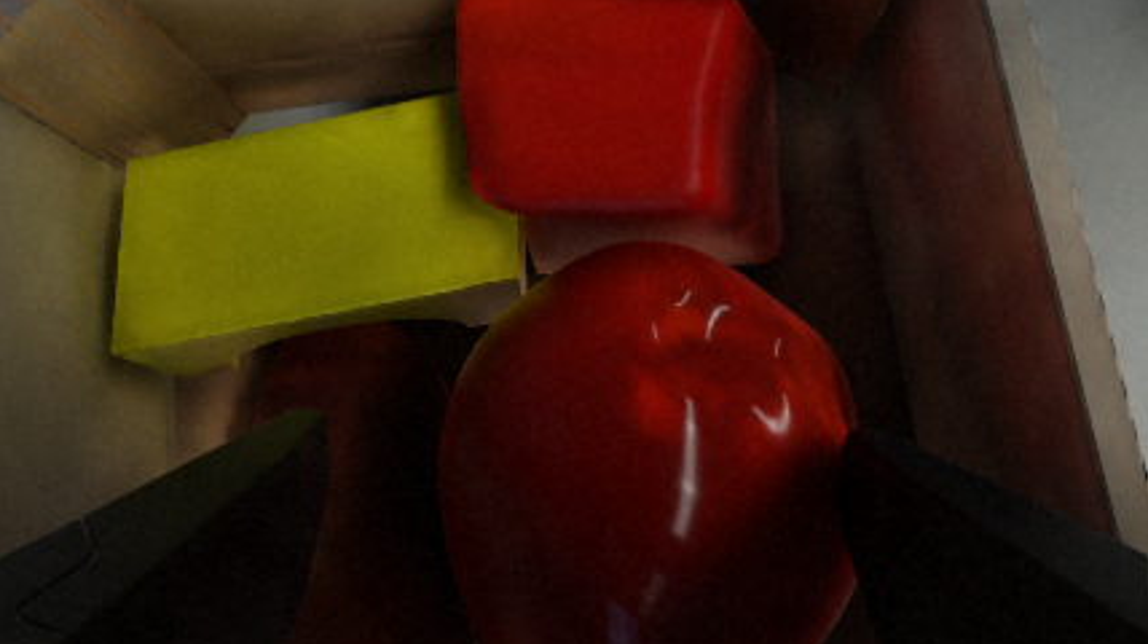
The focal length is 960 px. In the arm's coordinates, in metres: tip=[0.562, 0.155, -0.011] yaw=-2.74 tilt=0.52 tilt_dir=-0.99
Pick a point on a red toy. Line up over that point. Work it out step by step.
Red toy: pixel (583, 89)
Where the gripper would land: (592, 463)
Error right in the picture ≈ -0.001 m
Error up in the picture ≈ 0.049 m
Picture right, in the arm's axes = (cos(yaw), sin(yaw)) = (cos(-2.74), sin(-2.74)) = (-0.920, -0.391)
Picture up, in the arm's axes = (-sin(yaw), cos(yaw)) = (0.391, -0.920)
Move = error right * picture right + error up * picture up = -0.001 * (-0.920, -0.391) + 0.049 * (0.391, -0.920) = (0.020, -0.045) m
New position = tip + move = (0.562, 0.155) + (0.020, -0.045) = (0.582, 0.110) m
Distance to move = sqrt(0.020^2 + (-0.045)^2) = 0.049 m
Lined up already (within 0.02 m)? 0.049 >= 0.02, so no
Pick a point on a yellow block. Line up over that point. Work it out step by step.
Yellow block: pixel (400, 234)
Where the gripper would land: (592, 463)
Error right in the picture ≈ -0.028 m
Error up in the picture ≈ 0.032 m
Picture right, in the arm's axes = (cos(yaw), sin(yaw)) = (cos(-2.74), sin(-2.74)) = (-0.920, -0.391)
Picture up, in the arm's axes = (-sin(yaw), cos(yaw)) = (0.391, -0.920)
Move = error right * picture right + error up * picture up = -0.028 * (-0.920, -0.391) + 0.032 * (0.391, -0.920) = (0.038, -0.018) m
New position = tip + move = (0.562, 0.155) + (0.038, -0.018) = (0.600, 0.137) m
Distance to move = sqrt(0.038^2 + (-0.018)^2) = 0.042 m
Lined up already (within 0.02 m)? 0.042 >= 0.02, so no
